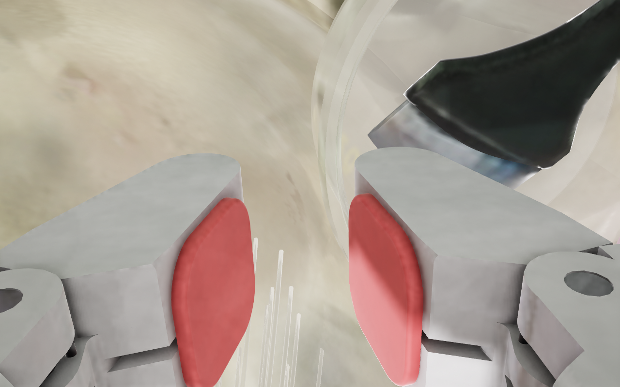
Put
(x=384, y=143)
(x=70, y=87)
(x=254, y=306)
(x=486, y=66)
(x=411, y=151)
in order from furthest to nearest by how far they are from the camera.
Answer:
(x=254, y=306) > (x=70, y=87) > (x=384, y=143) > (x=486, y=66) > (x=411, y=151)

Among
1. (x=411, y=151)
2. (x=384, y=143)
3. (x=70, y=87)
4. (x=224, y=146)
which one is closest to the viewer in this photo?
(x=411, y=151)

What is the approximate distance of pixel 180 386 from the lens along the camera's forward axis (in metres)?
0.10

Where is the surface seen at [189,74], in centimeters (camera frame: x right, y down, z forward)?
(-7.8, -7.7, 37.7)

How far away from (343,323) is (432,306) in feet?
1.18

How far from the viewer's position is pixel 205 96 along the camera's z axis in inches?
15.47

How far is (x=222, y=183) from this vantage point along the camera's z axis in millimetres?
113

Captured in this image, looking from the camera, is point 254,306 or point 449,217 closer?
point 449,217

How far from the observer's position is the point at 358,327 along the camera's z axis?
42.9 centimetres

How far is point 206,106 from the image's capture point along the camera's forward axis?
0.40 m

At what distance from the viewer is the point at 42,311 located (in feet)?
0.25

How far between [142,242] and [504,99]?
134 mm

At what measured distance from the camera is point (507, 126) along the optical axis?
0.637 ft

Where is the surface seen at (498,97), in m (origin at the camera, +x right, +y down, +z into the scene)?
(0.060, -0.031, 0.186)

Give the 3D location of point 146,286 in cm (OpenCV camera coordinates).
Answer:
(-2.5, 1.4, 8.9)

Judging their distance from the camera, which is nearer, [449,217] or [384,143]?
[449,217]

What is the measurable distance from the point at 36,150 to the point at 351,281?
0.37 m

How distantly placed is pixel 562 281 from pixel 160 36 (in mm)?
307

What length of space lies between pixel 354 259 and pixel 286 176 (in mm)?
304

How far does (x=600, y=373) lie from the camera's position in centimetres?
6.2

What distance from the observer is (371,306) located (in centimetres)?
11.2

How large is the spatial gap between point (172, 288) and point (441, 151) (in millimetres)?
135

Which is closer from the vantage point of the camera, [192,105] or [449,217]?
[449,217]
